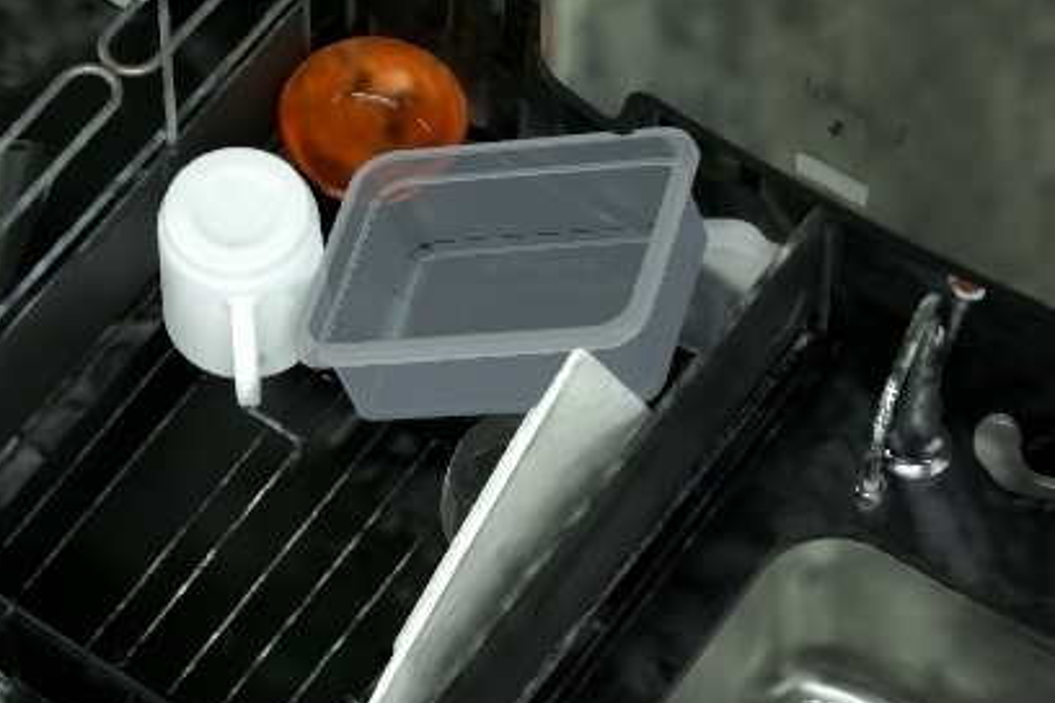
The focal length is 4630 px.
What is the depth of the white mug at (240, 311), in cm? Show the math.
Real size ≈ 11.9 cm
Edge pixels: (240, 147), (240, 402)
Size in the image = 402 - 147 = 255 px
Depth = focal length * real size / size in the image = 4630 * 11.9 / 255 = 216.1 cm
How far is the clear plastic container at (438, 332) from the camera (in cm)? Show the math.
Real size ≈ 18.4 cm
Edge pixels: (307, 293), (702, 260)
Size in the image = sqrt((702 - 307)^2 + (293 - 260)^2) = 396 px
Depth = focal length * real size / size in the image = 4630 * 18.4 / 396 = 215.1 cm
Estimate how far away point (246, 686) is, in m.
2.179
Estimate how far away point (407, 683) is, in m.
2.000
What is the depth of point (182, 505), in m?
2.235
